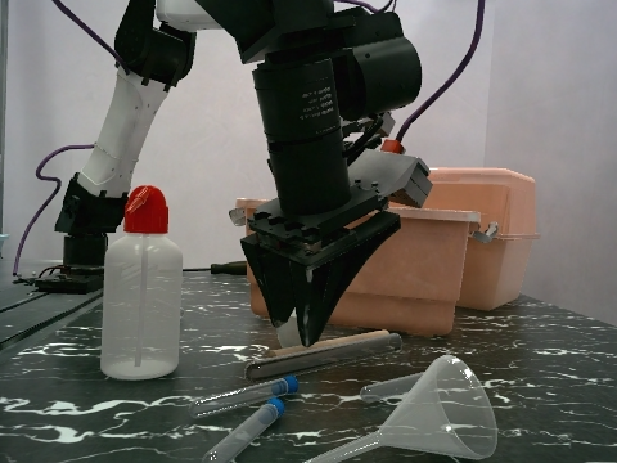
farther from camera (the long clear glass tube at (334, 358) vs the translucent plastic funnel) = The long clear glass tube.
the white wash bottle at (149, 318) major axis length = 11 centimetres.
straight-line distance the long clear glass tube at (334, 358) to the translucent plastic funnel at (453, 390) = 18 centimetres.
